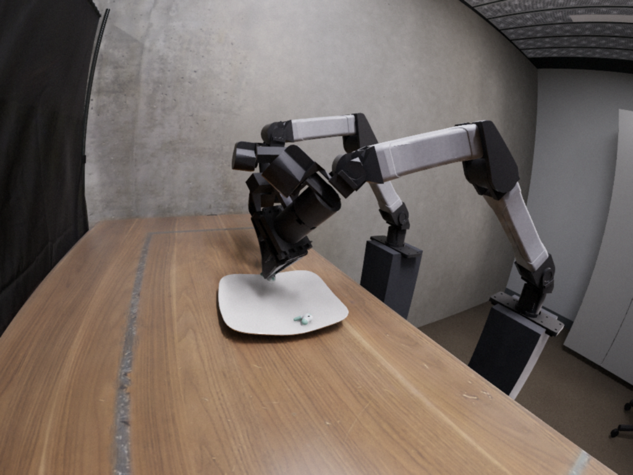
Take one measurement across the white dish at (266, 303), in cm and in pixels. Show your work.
Real size ~ 21.6 cm
Opposite edges: (219, 307), (339, 300)
Size in pixels = sqrt((339 - 219)**2 + (307 - 300)**2) = 120 px
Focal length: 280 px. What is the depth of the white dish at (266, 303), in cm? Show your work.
Distance from the camera = focal length * real size / size in pixels = 280 * 21.6 / 120 = 50.4 cm
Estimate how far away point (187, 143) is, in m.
1.008
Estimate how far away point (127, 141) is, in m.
0.897
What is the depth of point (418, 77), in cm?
136.7
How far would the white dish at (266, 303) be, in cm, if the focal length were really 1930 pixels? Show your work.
Distance from the camera = focal length * real size / size in pixels = 1930 * 21.6 / 120 = 347.4 cm
